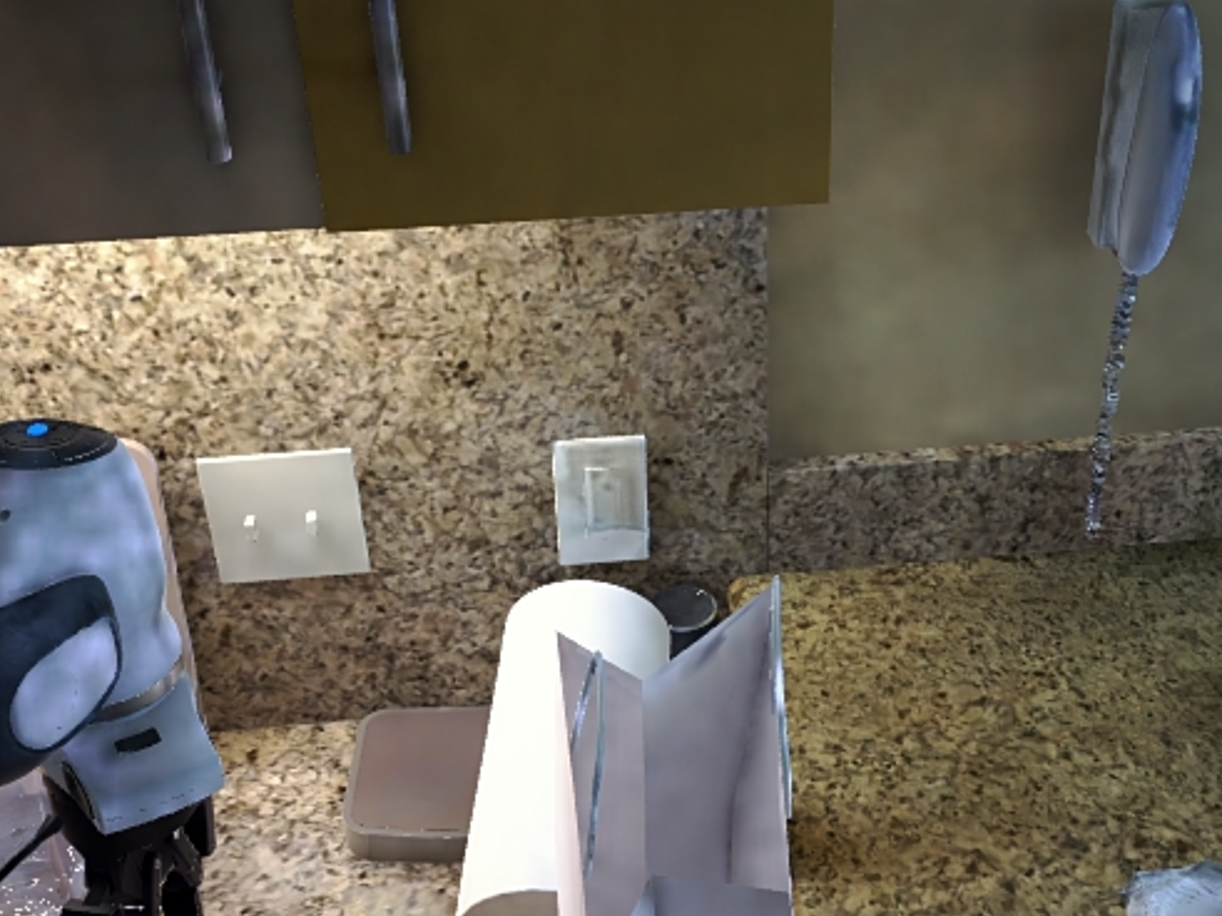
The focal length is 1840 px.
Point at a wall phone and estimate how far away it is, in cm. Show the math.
Location: (1168, 93)
Opposite edges: (1137, 276), (1188, 2)
Size in pixels = sqrt((1188 - 1137)^2 + (276 - 2)^2) = 279 px
Actual size: about 19.8 cm
Distance from the camera = focal length * actual size / size in pixels = 1840 * 19.8 / 279 = 130.6 cm
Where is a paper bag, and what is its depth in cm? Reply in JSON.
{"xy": [628, 822], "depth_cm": 107.4}
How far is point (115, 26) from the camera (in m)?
0.906
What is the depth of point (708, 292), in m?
1.361
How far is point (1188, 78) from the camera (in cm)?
123.0
